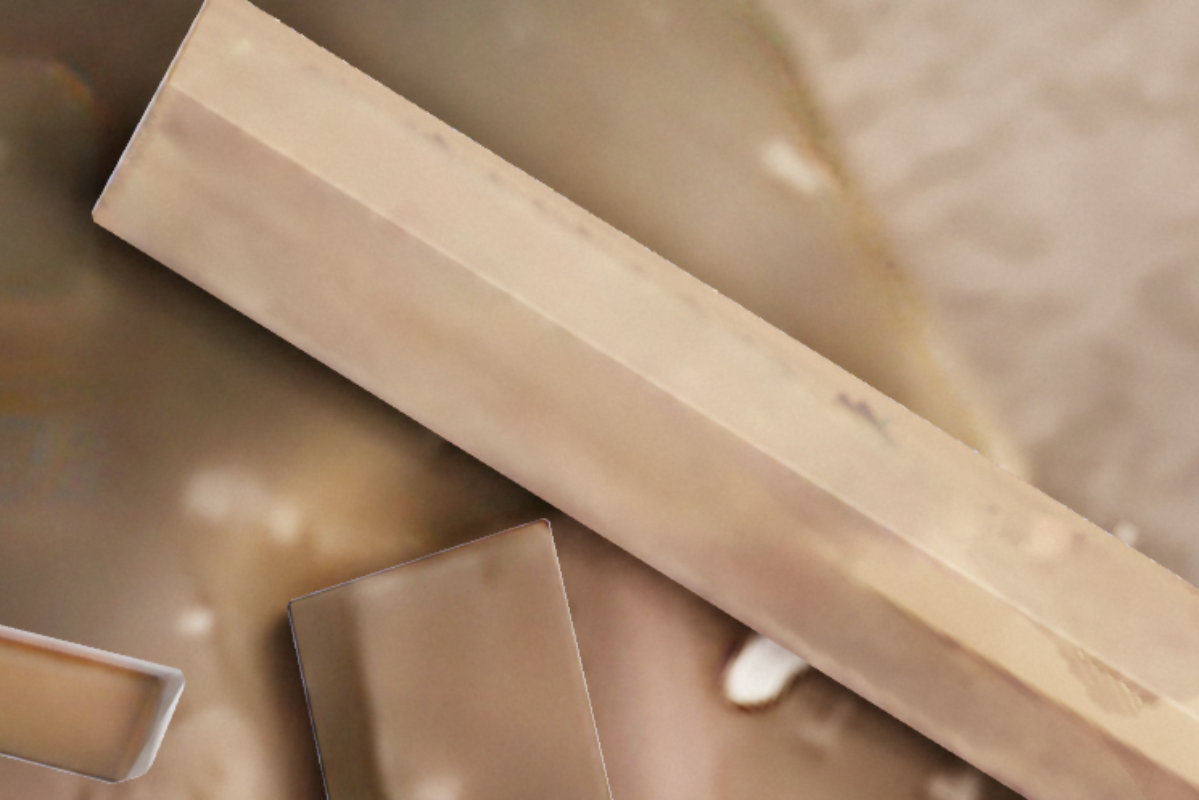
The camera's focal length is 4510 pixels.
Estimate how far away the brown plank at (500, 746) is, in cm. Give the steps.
True size ≈ 6.0 cm
Endpoints: (325, 786), (595, 725)
Apparent size = sqrt((595 - 325)^2 + (786 - 725)^2) = 277 px
Distance from the camera = focal length * true size / apparent size = 4510 * 6.0 / 277 = 97.7 cm
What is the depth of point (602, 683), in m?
0.971
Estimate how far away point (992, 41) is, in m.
0.986
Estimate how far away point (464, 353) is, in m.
0.940
